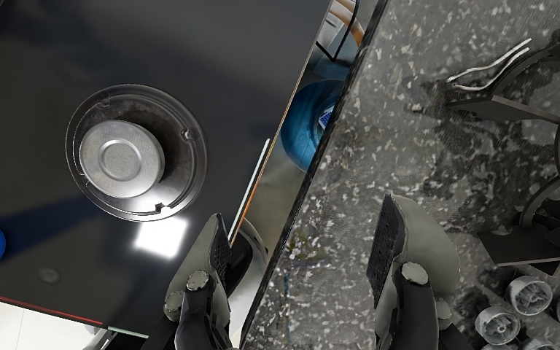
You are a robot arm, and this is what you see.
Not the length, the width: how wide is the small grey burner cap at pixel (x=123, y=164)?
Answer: 3.0 inches
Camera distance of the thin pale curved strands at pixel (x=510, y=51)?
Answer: 8.0 inches
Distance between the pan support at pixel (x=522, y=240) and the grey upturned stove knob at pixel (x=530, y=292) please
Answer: 3.1 inches
